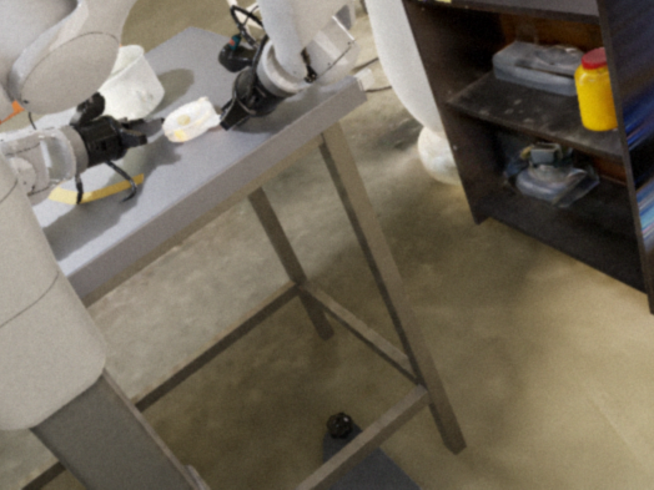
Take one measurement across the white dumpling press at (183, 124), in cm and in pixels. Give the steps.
Actual size ≈ 8.9 cm
Edges: (164, 135), (213, 108)
Apparent size = √((213 − 164)² + (135 − 108)²) = 56 px
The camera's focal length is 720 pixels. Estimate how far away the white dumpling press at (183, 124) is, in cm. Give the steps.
Distance = focal length × actual size ÷ apparent size = 720 × 8.9 ÷ 56 = 114.4 cm
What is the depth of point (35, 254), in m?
0.714
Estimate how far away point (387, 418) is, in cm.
147.6
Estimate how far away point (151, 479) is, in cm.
91.3
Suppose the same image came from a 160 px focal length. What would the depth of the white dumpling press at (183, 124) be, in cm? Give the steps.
Distance = focal length × actual size ÷ apparent size = 160 × 8.9 ÷ 56 = 25.4 cm
